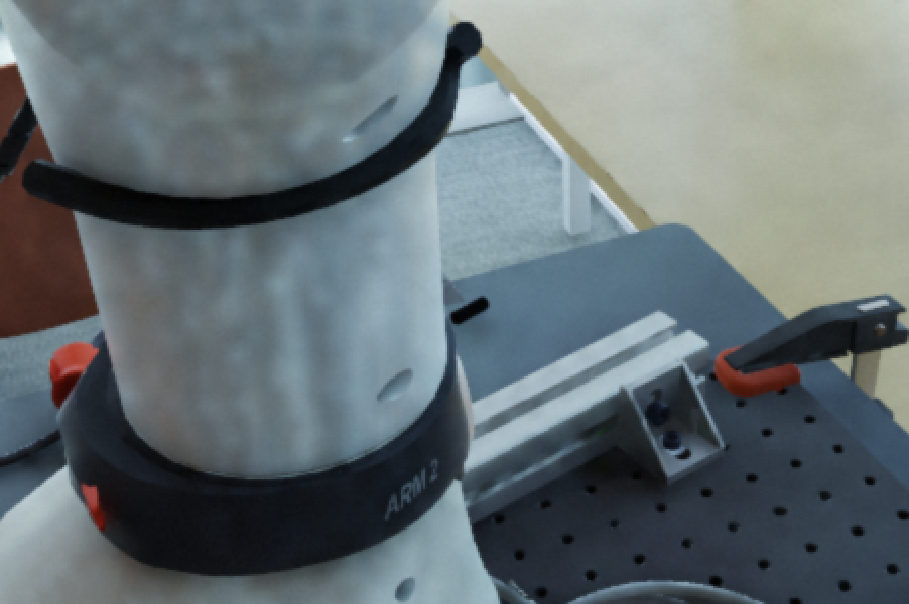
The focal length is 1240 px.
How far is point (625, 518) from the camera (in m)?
0.612
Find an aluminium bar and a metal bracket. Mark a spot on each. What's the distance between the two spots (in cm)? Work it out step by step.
Aluminium bar: pixel (553, 409), depth ~ 62.2 cm
Metal bracket: pixel (672, 411), depth ~ 65.6 cm
Offset across the image ~ 6.9 cm
Depth offset = 65.6 - 62.2 = 3.4 cm
Distance = sqrt(offset across the image**2 + depth offset**2) = sqrt(6.9**2 + 3.4**2) = 7.7 cm
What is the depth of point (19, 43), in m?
0.280
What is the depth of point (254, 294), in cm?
32.9
